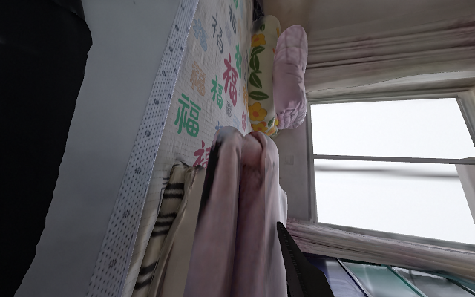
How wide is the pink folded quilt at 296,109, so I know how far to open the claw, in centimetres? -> ~21.4 centimetres
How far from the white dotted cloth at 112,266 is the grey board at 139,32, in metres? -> ~0.311 metres
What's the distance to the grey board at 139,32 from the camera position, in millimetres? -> ~200 millimetres
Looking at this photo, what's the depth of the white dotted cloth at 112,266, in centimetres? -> ~17.0 centimetres
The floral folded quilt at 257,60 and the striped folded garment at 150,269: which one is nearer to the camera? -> the striped folded garment
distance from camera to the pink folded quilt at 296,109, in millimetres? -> ~949 millimetres
